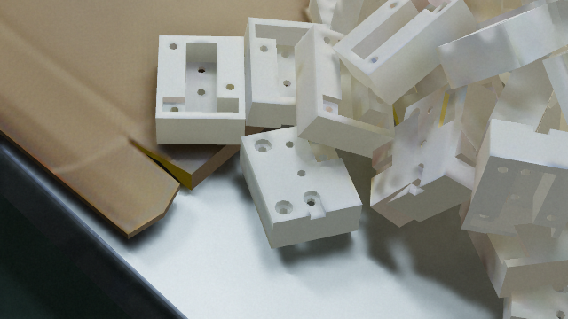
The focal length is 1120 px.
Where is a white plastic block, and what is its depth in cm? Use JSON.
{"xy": [201, 95], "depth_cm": 36.2}
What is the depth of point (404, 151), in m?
0.332
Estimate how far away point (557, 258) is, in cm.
31.0
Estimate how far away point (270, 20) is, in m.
0.367
